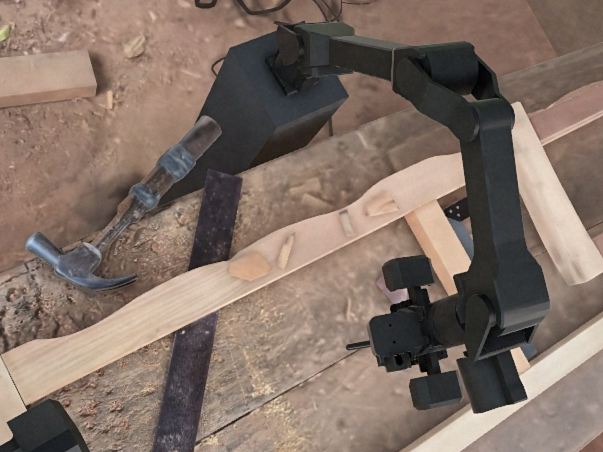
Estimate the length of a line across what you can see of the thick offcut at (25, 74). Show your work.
Actual size ≈ 10.9 cm
Endpoints: (24, 56), (29, 103)
Size in the image = √((29 - 24)² + (103 - 56)²) = 47 px
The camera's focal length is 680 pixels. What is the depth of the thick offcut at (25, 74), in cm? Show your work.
Depth = focal length × actual size / size in the image = 680 × 10.9 / 47 = 157.7 cm
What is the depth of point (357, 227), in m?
0.962
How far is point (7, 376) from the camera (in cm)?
76.6
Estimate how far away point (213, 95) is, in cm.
113.0
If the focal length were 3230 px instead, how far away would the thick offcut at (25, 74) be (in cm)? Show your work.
Depth = focal length × actual size / size in the image = 3230 × 10.9 / 47 = 749.1 cm
